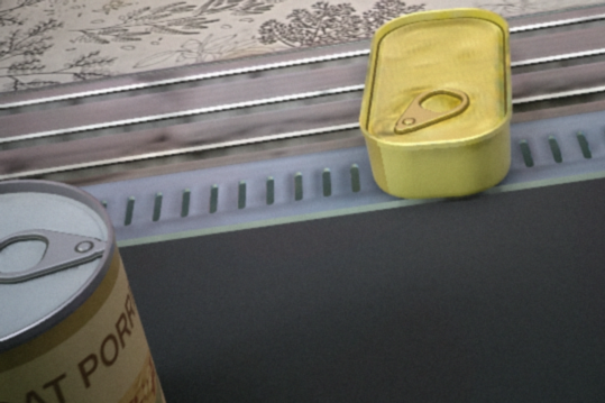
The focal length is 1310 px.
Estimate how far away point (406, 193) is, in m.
0.475
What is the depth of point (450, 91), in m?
0.490
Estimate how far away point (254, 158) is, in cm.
52.1
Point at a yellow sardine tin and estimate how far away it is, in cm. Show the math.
Position in the image: (464, 134)
Edges: (361, 103), (511, 103)
Size in pixels = 511 − 361 = 150 px
Real size ≈ 5.6 cm
Distance from the camera = focal length × real size / size in pixels = 1310 × 5.6 / 150 = 48.9 cm
